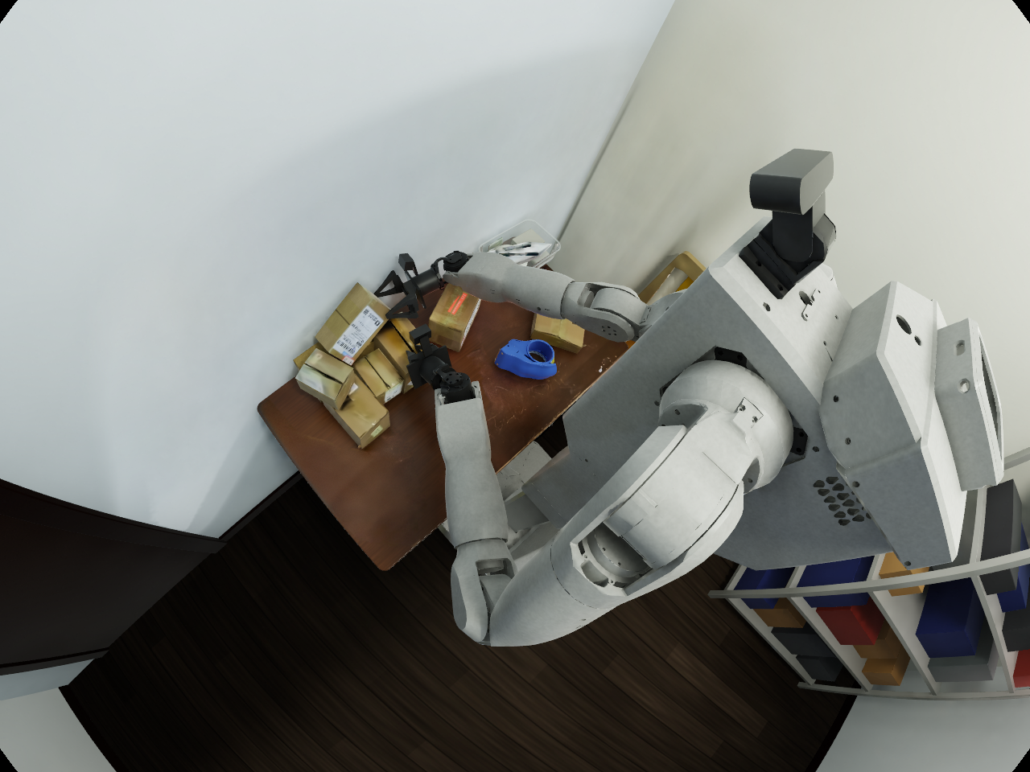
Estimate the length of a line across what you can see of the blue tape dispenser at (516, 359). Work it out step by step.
Physical span ≈ 16.4 cm
Endpoints: (495, 359), (554, 359)
Apparent span = 554 − 495 = 59 px
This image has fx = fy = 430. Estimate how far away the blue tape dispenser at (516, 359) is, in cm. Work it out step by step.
Depth = focal length × physical span / apparent span = 430 × 16.4 / 59 = 119.5 cm
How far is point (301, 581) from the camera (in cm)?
149.2
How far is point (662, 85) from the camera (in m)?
1.05
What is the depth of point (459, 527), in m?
0.70
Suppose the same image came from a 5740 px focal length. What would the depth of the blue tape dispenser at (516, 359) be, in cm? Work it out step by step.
Depth = focal length × physical span / apparent span = 5740 × 16.4 / 59 = 1595.5 cm
